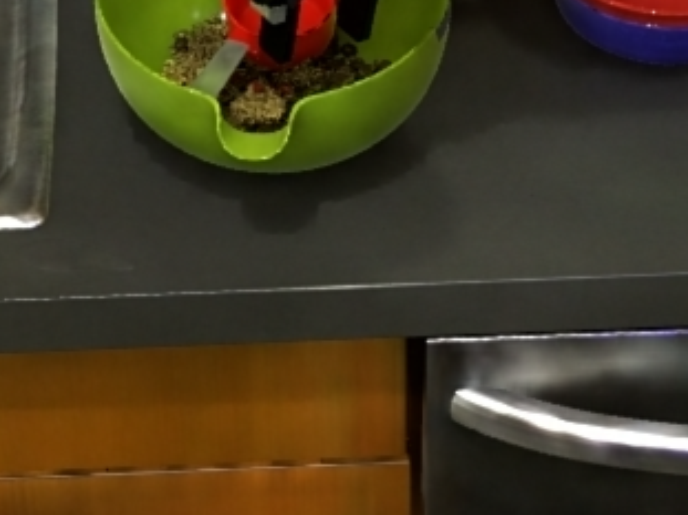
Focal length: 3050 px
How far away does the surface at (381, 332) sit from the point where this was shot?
1.56 m
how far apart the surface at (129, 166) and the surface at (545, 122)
0.22 m
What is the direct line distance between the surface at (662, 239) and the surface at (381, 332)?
0.15 m
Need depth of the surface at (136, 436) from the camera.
1.65 m
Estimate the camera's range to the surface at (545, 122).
1.63 m
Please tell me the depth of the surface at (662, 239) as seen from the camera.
1.56 m
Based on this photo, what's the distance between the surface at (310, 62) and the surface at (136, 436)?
0.22 m
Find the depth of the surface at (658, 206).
1.58 m
